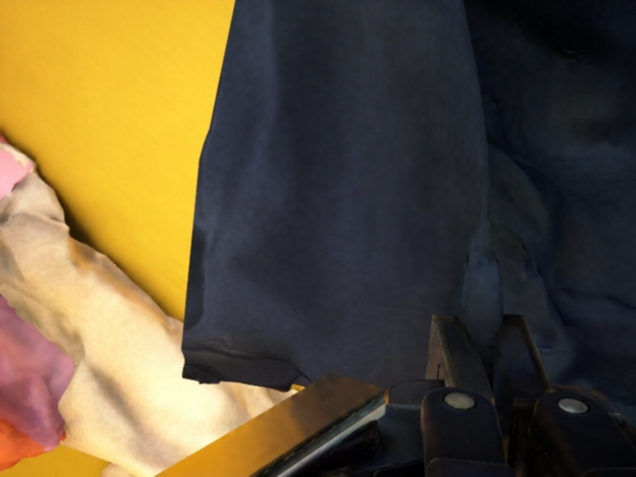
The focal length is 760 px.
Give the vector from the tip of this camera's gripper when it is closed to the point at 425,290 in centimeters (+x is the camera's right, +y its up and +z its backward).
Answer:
(-0.8, 1.3, -0.9)

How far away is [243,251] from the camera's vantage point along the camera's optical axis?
0.217 meters

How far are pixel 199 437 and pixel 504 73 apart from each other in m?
0.237

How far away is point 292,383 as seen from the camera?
24.0 centimetres

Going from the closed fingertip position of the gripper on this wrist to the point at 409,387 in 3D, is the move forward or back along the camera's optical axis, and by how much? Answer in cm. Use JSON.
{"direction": "back", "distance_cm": 3.0}

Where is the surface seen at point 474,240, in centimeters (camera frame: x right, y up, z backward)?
(3.4, 0.0, -16.3)

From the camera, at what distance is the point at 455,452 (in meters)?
0.109

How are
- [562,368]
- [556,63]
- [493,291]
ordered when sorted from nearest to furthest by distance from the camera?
[493,291] < [556,63] < [562,368]

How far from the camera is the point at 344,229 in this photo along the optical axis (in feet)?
0.605

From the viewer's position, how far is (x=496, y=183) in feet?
0.968

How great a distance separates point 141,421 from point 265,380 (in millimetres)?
176

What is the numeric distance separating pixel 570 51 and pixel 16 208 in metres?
0.269

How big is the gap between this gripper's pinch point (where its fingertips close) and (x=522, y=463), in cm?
4.4

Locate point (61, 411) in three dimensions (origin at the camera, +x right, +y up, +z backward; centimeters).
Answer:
(-13.3, -9.0, -39.5)

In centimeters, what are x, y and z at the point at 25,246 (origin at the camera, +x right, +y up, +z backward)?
(-14.3, -0.4, -37.2)

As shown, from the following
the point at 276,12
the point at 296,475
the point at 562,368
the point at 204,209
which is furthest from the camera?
the point at 562,368

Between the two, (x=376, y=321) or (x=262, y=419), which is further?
(x=376, y=321)

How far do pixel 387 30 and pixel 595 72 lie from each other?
0.454 feet

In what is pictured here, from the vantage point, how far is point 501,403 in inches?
5.60

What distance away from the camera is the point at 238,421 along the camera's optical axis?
399 millimetres

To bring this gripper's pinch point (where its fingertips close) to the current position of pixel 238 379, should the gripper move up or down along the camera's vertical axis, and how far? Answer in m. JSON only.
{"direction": "down", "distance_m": 0.023}

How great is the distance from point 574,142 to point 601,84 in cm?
2.5

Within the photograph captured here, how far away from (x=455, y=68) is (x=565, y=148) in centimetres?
14.8

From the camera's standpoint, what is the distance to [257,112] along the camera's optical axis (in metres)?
0.197

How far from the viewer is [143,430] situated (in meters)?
0.396

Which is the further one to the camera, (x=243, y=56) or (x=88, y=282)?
(x=88, y=282)

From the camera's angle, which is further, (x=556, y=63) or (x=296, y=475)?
(x=556, y=63)
